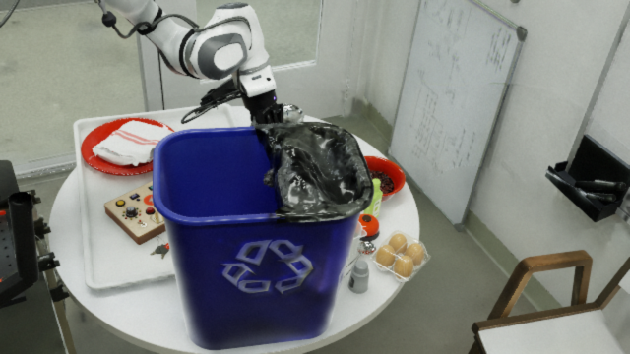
What is the distance between the blue trash bin seen at (227, 221) and the spot at (400, 26), measured point to point? Measure in feet. A rough figure will do. Spell it out.
Seven feet
is the chair seen at (589, 323) nearer to camera compared to the egg carton seen at (394, 253)
No
How far is the spot at (403, 289) beyond the blue trash bin seen at (227, 221) as seen from the camera? Measure in feet. A rough figure will do. Spell it out.
Five feet
